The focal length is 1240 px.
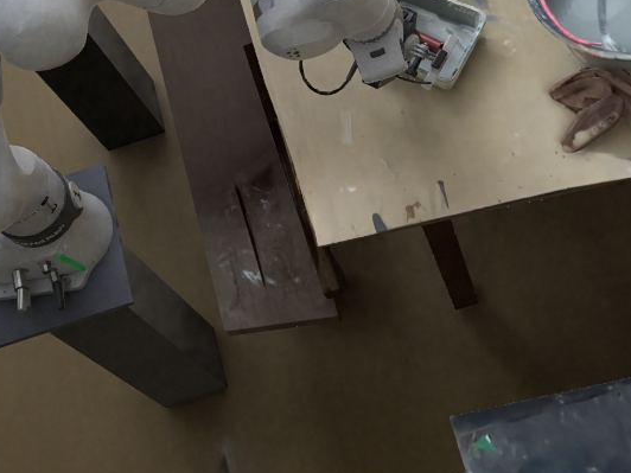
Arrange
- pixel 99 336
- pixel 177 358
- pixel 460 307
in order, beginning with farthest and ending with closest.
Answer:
pixel 460 307 > pixel 177 358 > pixel 99 336

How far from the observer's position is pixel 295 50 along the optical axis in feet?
5.391

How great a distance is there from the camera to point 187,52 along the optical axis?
2351mm

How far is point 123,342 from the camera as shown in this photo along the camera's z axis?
2.177 metres

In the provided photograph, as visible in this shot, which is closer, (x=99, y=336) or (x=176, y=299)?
(x=99, y=336)

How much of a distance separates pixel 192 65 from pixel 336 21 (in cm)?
76.7

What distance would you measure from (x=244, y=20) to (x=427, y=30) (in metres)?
0.517

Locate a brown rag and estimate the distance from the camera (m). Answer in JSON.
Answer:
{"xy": [597, 103], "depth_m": 1.795}

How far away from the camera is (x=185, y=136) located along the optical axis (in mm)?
2289

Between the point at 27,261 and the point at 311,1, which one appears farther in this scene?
the point at 27,261

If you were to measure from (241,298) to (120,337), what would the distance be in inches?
8.47

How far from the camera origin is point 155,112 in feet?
9.064

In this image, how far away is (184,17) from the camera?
7.808ft

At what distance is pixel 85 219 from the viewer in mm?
1876

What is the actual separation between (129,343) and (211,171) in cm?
33.7

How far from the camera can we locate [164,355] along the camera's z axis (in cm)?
228.6

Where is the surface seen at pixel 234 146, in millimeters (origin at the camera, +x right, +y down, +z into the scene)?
(-145, -162, 2260)

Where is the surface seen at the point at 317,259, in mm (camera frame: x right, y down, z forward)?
(3, 38, 2107)
